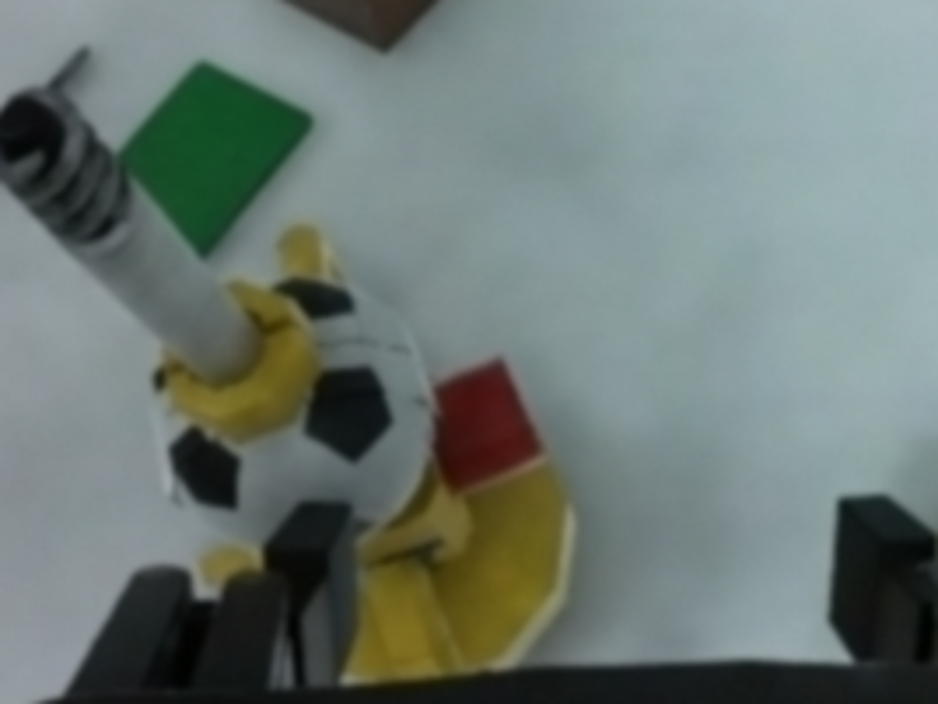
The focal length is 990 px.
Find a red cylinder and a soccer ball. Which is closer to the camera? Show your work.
Red cylinder: pixel (491, 453), depth ~ 17.1 cm
Soccer ball: pixel (309, 313), depth ~ 13.6 cm
Compare the depths: 13.6 < 17.1
Answer: soccer ball
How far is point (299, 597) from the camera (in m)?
0.096
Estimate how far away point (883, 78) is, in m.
0.286
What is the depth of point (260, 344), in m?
0.124
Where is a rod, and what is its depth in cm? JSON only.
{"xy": [29, 131], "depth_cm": 7.8}
